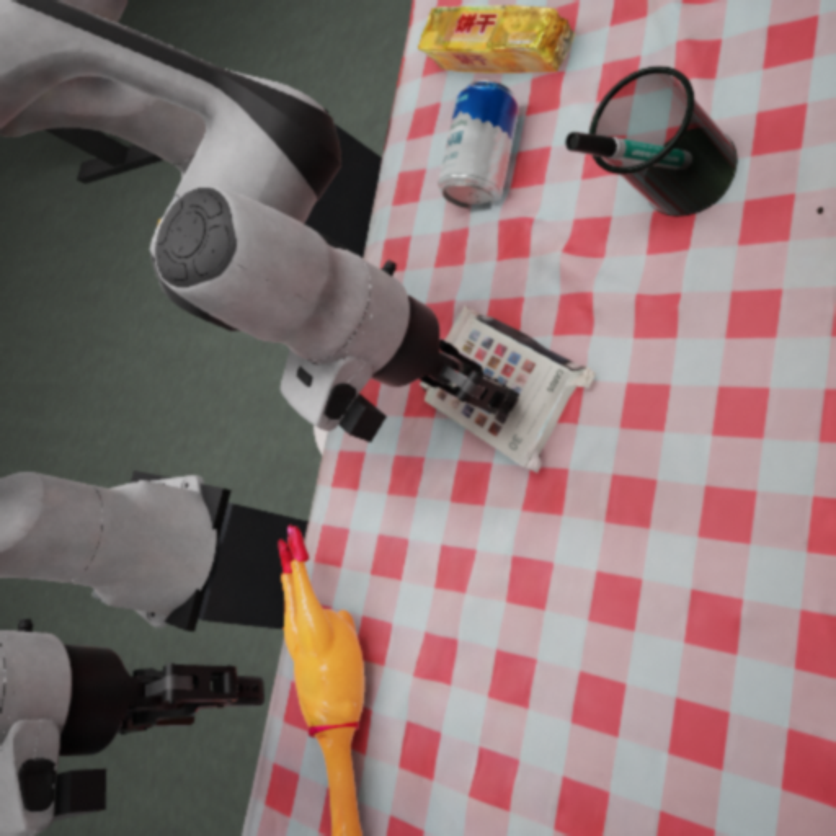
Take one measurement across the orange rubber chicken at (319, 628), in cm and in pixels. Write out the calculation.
Actual span ≈ 24.5 cm
Edge pixels: (296, 525), (355, 790)
Span in the image = √((355 - 296)² + (790 - 525)²) = 271 px
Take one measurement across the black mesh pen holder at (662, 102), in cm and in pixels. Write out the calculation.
Actual span ≈ 12.8 cm
Edge pixels: (610, 89), (719, 198)
Span in the image = √((719 - 610)² + (198 - 89)²) = 154 px
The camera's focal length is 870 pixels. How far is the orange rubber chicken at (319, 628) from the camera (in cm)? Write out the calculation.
Distance from the camera = focal length × actual span / span in the image = 870 × 24.5 / 271 = 78.7 cm
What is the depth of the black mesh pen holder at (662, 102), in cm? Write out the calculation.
Distance from the camera = focal length × actual span / span in the image = 870 × 12.8 / 154 = 72.3 cm
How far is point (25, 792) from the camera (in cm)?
54.1
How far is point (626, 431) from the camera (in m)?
0.729
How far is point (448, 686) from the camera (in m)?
0.772
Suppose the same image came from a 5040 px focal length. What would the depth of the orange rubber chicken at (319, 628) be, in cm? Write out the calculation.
Distance from the camera = focal length × actual span / span in the image = 5040 × 24.5 / 271 = 455.6 cm
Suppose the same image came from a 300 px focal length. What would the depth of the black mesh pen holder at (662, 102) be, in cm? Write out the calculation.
Distance from the camera = focal length × actual span / span in the image = 300 × 12.8 / 154 = 24.9 cm
